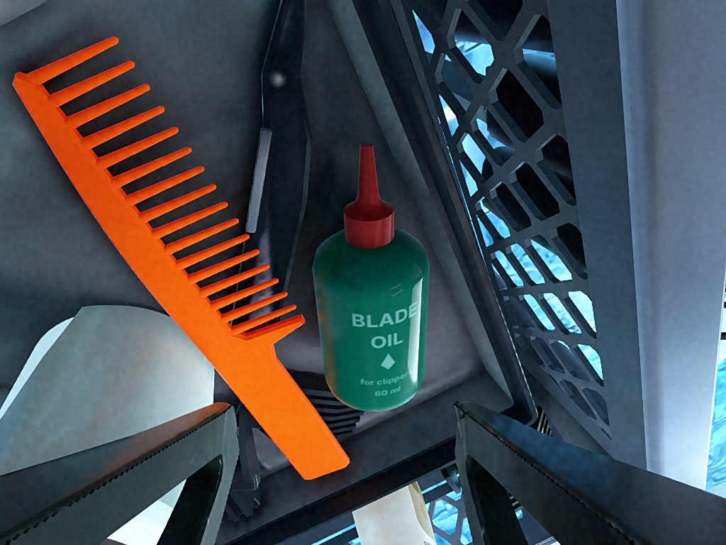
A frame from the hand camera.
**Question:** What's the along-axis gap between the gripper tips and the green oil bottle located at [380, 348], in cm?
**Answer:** 5.2 centimetres along the approach axis.

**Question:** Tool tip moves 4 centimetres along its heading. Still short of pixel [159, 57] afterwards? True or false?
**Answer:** True.

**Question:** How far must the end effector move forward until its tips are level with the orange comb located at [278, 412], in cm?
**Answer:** About 8.3 centimetres, forward only.

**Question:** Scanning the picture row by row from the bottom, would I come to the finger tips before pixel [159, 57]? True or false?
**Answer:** True.

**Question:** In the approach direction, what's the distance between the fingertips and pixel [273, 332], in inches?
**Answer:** Looks like 2.8 inches.

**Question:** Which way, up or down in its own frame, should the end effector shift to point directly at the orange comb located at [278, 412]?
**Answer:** It's down in the gripper's frame.

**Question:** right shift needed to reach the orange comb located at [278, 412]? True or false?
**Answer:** False.

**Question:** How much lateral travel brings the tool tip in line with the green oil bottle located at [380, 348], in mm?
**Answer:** It comes to 10 millimetres right.

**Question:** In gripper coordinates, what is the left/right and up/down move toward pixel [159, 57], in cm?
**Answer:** The gripper should go 5.6 centimetres left and 9.0 centimetres up.

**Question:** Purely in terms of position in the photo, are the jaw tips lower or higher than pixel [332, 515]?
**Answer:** In the photo, the jaw tips appear higher than pixel [332, 515].

